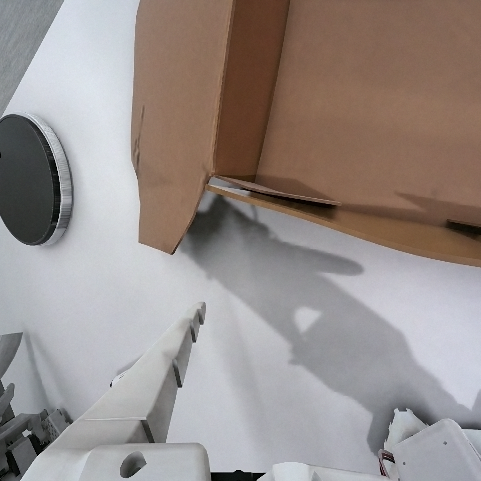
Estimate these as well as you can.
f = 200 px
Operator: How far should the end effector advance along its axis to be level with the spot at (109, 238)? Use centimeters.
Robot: around 13.5 cm
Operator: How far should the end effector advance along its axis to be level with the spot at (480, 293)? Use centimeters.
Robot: around 0.7 cm
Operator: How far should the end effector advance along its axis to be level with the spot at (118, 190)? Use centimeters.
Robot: around 13.9 cm
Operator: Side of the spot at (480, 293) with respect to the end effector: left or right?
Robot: right
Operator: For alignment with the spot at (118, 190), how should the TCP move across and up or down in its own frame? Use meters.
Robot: 0.133 m to the left, 0.042 m up
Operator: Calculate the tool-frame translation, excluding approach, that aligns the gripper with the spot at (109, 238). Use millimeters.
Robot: 155 mm to the left, 16 mm down
